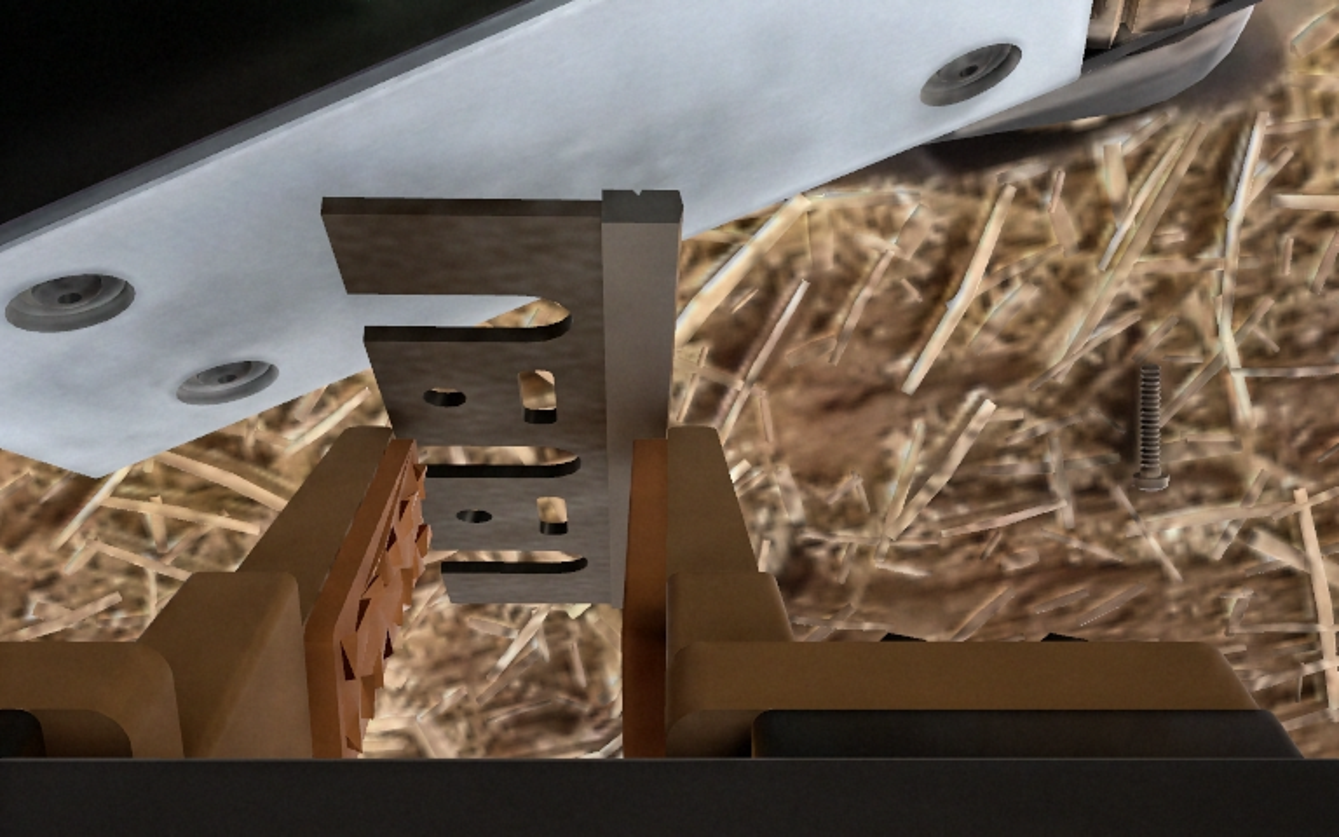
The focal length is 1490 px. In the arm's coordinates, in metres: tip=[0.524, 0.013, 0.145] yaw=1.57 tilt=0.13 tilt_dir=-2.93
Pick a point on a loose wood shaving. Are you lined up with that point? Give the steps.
Loose wood shaving: at (914, 382)
Spot straight below the gripper: (630, 243)
Gap right in the image ≈ 0.058 m
Gap up in the image ≈ -0.027 m
Image right, in the arm's axes = (cos(yaw), sin(yaw)) = (cos(1.57), sin(1.57)) = (0.001, 1.000)
Image up, in the arm's axes = (-sin(yaw), cos(yaw)) = (-1.000, 0.001)
Move = gap right · image right + gap up · image up = 0.058 · (0.001, 1.000) + (-0.027) · (-1.000, 0.001) = (0.027, 0.058) m
Goal = tip + move = (0.524, 0.013) + (0.027, 0.058) = (0.551, 0.071) m
Distance to move = √(0.027² + 0.058²) = 0.064 m
Lined up (within 0.02 m)? 0.064 ≥ 0.02, so no
